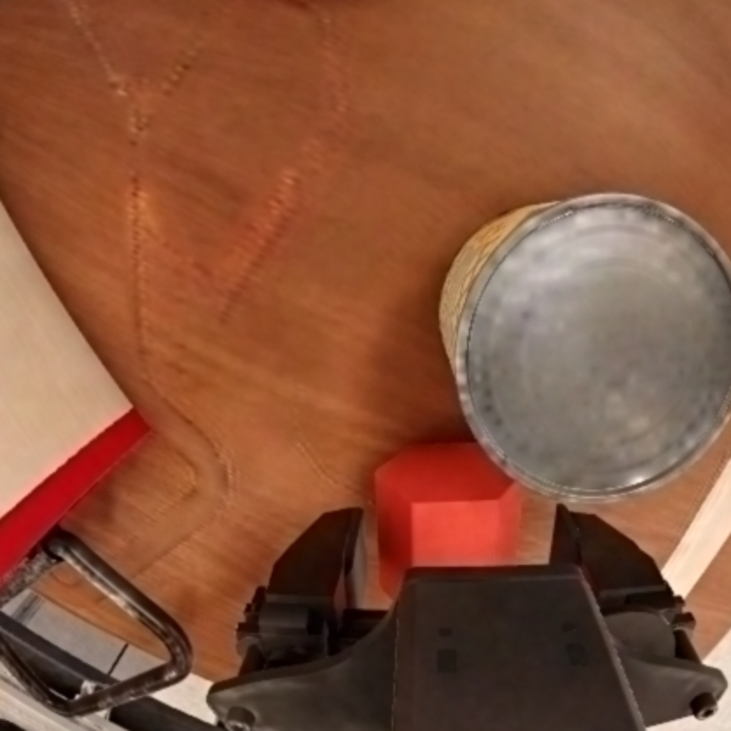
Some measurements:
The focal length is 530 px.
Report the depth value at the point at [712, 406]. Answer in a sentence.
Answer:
The point at [712, 406] lies at roughly 9.8 cm from the camera.
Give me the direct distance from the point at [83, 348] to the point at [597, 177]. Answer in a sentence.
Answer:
From the point at [83, 348] to the point at [597, 177] it is 16.4 cm.
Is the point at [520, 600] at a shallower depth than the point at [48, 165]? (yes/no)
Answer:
yes
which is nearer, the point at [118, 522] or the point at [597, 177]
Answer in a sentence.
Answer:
Comparing how far the point at [118, 522] and the point at [597, 177] are from the camera, the nearer is the point at [597, 177].
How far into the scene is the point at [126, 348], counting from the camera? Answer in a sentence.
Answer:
The distance from the camera to the point at [126, 348] is 15.9 cm.
